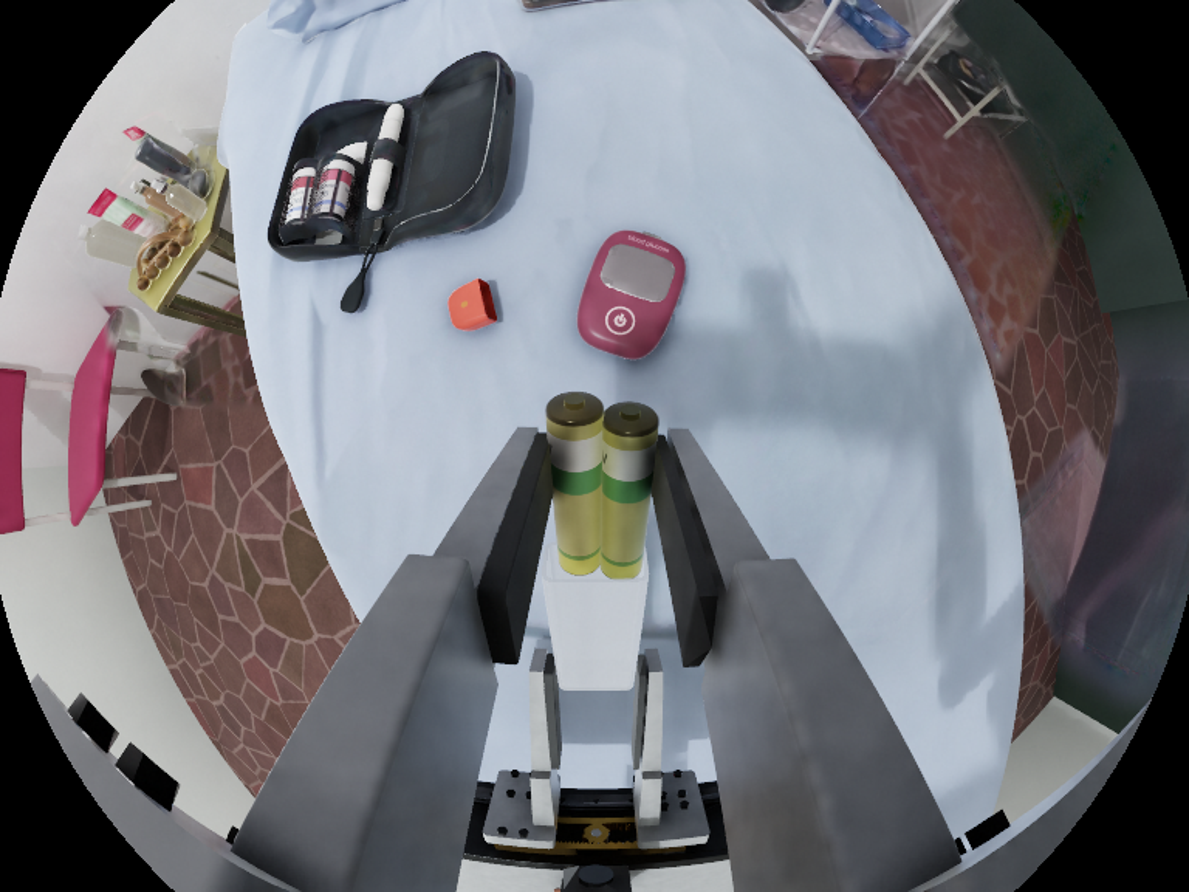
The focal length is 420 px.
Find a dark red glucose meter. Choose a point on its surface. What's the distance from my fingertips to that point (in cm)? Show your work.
Where the fingertips would meet: pixel (602, 460), depth: about 8.3 cm
Dark red glucose meter: pixel (609, 302), depth: about 23.2 cm
Forward = object depth - fingertip depth = 23.2 - 8.3 = 14.9 cm
Right of the fingertips: about 0.7 cm
Down from the fingertips: about -8.5 cm
Total distance = sqrt(forward^2 + right^2 + down^2) = sqrt(14.9^2 + 0.7^2 + (-8.5)^2) = 17.2 cm
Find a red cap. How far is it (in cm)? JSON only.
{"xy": [477, 304], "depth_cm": 23.1}
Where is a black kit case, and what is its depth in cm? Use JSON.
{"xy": [454, 188], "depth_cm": 23.5}
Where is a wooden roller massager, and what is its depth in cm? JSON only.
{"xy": [180, 231], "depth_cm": 40.7}
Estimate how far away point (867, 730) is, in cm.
1.9
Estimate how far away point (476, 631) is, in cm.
3.9
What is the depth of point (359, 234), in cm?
24.6
